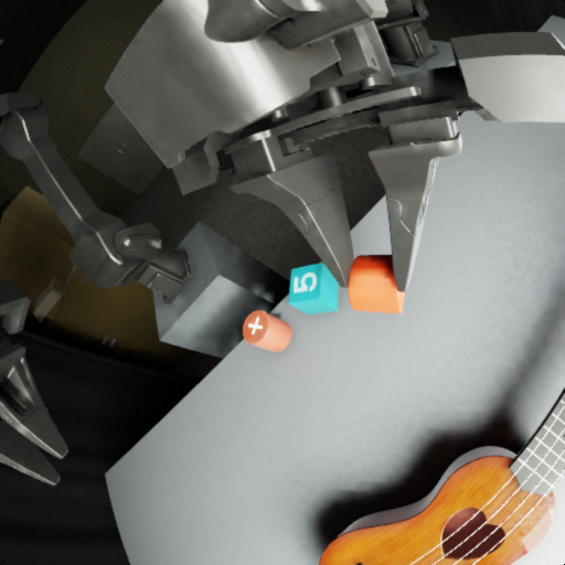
1. Tell me the distance from the camera to the teal cube seen at 320,284.
A. 20.0 centimeters
B. 41.0 centimeters
A
2. Depth of the red cylinder block seen at 368,292 from the viewer?
A. 7.3 centimeters
B. 13.7 centimeters
B
3. Can you measure the teal cube seen at 320,284 to the red cylinder block seen at 368,292?
A. 6.5 centimeters
B. 1.7 centimeters
C. 3.3 centimeters
D. 12.9 centimeters
A
4. What's the distance to the spot at 196,498 from the camera position?
A. 21.9 centimeters
B. 14.9 centimeters
C. 10.1 centimeters
D. 32.3 centimeters
A
5. What's the 3D distance the spot at 87,272 to the spot at 49,141?
A. 19.1 centimeters
B. 9.3 centimeters
A
6. Give me the direct distance from the spot at 564,234 to the spot at 171,502.
A. 73.9 centimeters
B. 46.3 centimeters
C. 188.1 centimeters
D. 117.9 centimeters
B
7. Which sits in front relative to the camera, the spot at 454,72 or the spot at 87,272?
A. the spot at 87,272
B. the spot at 454,72
B
8. What distance is there between the spot at 196,498 and the spot at 471,117?
A. 81.4 centimeters
B. 48.9 centimeters
B
